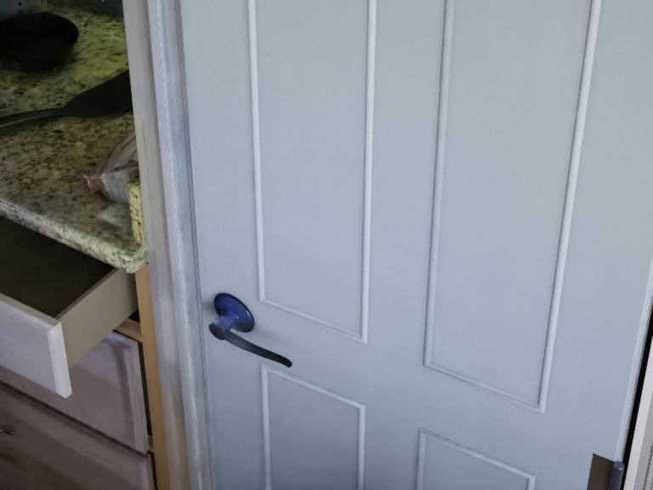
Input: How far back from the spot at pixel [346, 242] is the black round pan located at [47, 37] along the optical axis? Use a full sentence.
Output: The black round pan located at [47, 37] is farther from the camera than the spot at pixel [346, 242] by 0.73 metres.
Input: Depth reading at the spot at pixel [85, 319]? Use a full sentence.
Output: Looking through the camera, the spot at pixel [85, 319] is about 2.03 metres away.
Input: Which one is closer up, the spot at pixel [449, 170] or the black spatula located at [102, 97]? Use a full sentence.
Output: The nearer to the camera, of the spot at pixel [449, 170] and the black spatula located at [102, 97], is the spot at pixel [449, 170].
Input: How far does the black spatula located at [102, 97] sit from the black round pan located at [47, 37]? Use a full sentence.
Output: The direct distance between the black round pan located at [47, 37] and the black spatula located at [102, 97] works out to 0.23 metres.
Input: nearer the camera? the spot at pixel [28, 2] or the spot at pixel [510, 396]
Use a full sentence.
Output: Of the spot at pixel [28, 2] and the spot at pixel [510, 396], the shallower in depth is the spot at pixel [510, 396].
